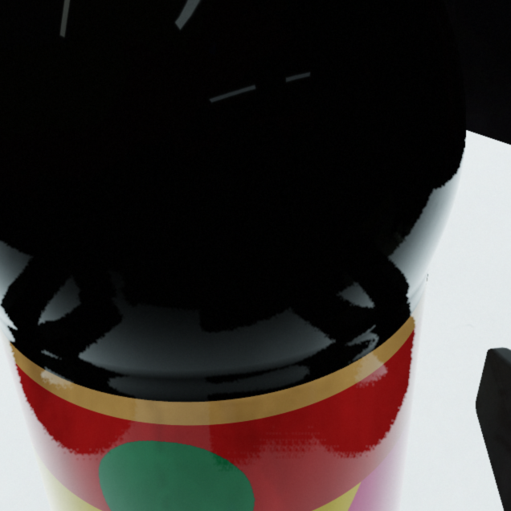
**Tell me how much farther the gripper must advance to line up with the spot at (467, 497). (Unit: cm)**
8.4cm

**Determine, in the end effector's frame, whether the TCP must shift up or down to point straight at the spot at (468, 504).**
down

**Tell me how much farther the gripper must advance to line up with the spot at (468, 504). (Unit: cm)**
8.1cm

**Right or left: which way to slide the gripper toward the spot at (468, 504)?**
right

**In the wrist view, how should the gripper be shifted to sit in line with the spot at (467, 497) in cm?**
9.9cm to the right; 15.1cm down

